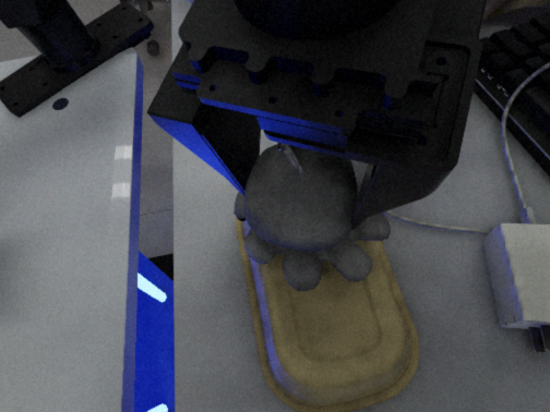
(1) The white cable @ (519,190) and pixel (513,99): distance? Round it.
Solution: 8 centimeters.
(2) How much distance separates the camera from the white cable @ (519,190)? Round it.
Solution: 26 centimeters.
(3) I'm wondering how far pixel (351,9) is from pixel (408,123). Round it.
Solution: 3 centimeters.
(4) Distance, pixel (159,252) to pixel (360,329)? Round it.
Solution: 100 centimeters.
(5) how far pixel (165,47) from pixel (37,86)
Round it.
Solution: 134 centimeters.
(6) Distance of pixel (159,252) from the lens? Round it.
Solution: 110 centimeters.
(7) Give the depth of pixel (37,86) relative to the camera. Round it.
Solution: 39 centimeters.
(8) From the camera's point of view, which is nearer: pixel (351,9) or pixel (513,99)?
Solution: Pixel (351,9).
